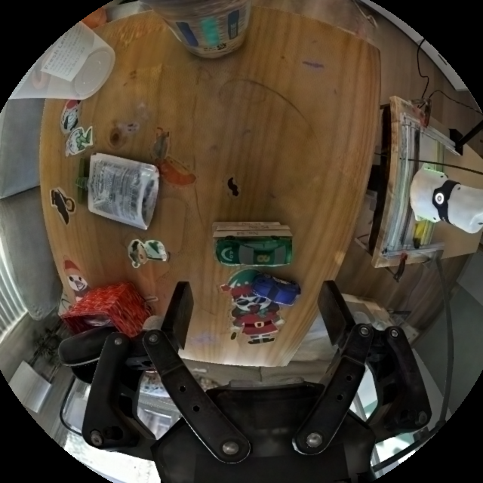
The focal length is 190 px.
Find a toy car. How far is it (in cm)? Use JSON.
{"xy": [280, 250], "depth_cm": 16.2}
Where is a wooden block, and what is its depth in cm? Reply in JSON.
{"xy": [232, 227], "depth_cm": 19.4}
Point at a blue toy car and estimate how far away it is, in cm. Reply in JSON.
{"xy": [274, 284], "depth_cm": 22.9}
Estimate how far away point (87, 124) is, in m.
0.154
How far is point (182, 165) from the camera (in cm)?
18.7
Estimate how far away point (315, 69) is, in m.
0.138
